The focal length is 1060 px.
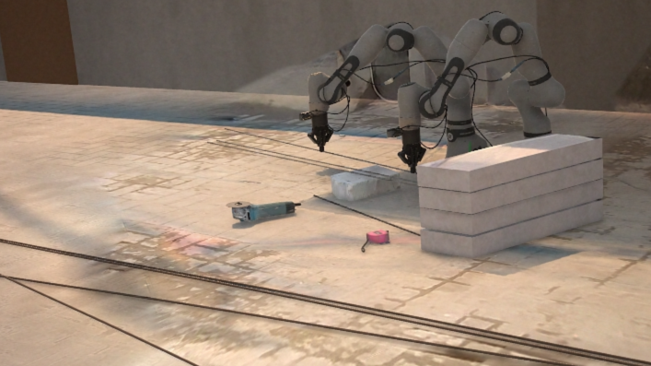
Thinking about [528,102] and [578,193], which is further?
[528,102]

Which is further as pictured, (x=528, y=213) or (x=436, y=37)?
(x=436, y=37)

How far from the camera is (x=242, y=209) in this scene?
4127 mm

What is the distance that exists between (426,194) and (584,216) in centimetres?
60.7

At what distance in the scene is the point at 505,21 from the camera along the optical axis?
4.05 meters

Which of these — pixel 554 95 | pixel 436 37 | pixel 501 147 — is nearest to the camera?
pixel 501 147

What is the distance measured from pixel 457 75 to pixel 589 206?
29.21 inches

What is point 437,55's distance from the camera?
458.5 cm

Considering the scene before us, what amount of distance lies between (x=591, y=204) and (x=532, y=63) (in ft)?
2.32

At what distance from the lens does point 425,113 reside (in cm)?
411.2

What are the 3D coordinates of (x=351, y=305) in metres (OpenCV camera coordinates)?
(0.077, 0.368, 3.174)

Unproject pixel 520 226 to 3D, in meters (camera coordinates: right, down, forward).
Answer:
(0.663, 0.147, 3.589)

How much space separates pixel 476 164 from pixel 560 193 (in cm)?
37.3

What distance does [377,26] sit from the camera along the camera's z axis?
4.63 meters

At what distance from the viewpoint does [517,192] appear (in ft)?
11.64

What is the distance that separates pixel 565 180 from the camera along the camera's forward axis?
365.9 cm

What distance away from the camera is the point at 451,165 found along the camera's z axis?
3.51m
